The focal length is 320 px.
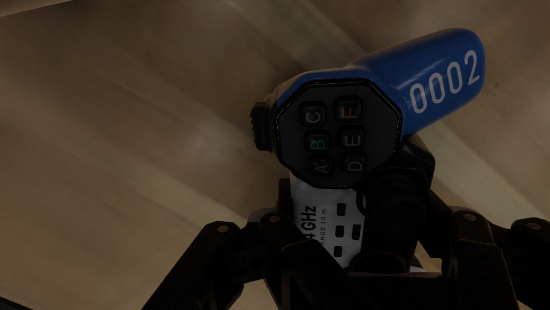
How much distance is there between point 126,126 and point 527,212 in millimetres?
264

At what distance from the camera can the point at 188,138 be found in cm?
19.0

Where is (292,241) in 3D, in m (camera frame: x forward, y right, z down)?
(0.104, 0.006, 0.028)

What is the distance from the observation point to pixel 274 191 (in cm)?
20.9

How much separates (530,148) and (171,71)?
21.4cm

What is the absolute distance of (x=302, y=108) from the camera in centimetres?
11.0

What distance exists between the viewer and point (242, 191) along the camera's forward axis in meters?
0.209

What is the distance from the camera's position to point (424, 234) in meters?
0.137

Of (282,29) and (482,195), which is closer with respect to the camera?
(282,29)

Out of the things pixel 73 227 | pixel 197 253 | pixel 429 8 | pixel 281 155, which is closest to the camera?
pixel 197 253

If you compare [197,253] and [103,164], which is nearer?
[197,253]

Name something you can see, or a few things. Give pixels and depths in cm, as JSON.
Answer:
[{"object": "video game controller", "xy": [311, 125], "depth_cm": 11.3}]

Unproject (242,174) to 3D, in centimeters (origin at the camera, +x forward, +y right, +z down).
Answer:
(20.2, -2.1, 1.2)

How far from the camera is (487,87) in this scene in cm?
17.4

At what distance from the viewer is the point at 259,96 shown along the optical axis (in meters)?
0.177

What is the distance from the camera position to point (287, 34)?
0.161m

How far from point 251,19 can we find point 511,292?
14.6cm

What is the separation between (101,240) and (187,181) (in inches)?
3.42
